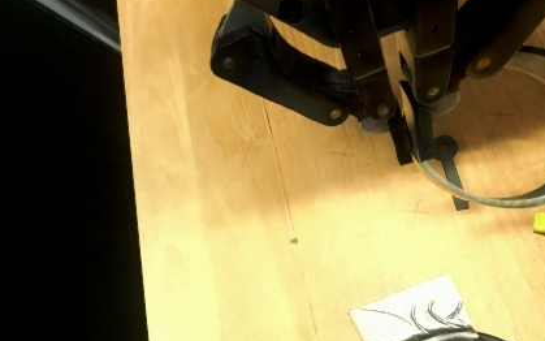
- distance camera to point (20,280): 456 mm
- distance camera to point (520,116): 201 mm
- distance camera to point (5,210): 452 mm
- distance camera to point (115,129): 682 mm
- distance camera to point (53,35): 574 mm
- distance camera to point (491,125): 207 mm
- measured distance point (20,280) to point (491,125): 575 mm
